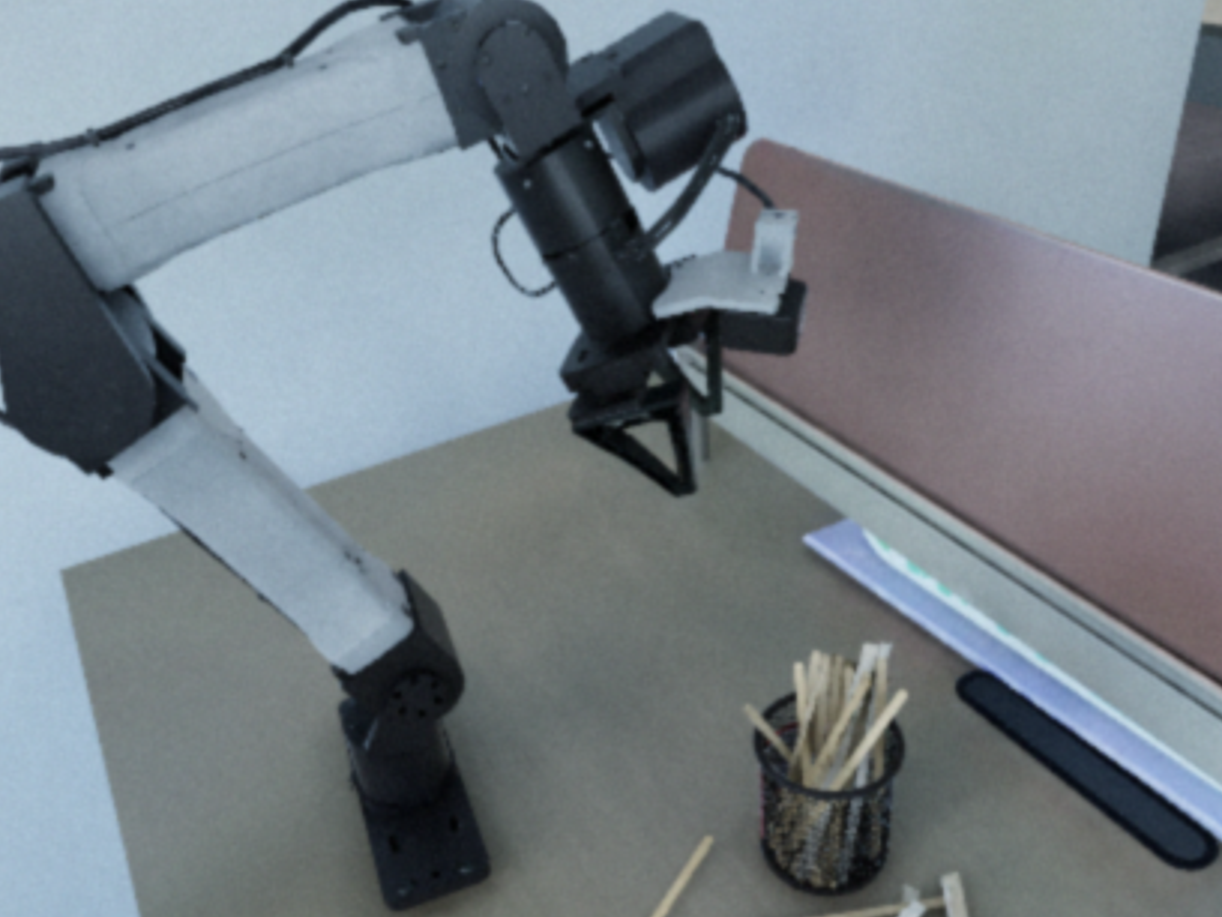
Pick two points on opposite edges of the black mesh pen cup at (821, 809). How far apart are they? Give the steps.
Real span ≈ 8.0 cm
Edge pixels: (760, 812), (892, 806)
Span in pixels = √((892 - 760)² + (812 - 806)²) = 132 px
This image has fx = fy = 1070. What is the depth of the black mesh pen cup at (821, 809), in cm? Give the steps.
Distance = focal length · real span / span in pixels = 1070 · 8.0 / 132 = 64.8 cm
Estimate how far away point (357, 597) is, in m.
0.629
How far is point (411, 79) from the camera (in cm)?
48.4
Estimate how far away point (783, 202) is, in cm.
89.9
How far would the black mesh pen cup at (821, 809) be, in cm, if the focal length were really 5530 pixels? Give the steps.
Distance = focal length · real span / span in pixels = 5530 · 8.0 / 132 = 335.2 cm
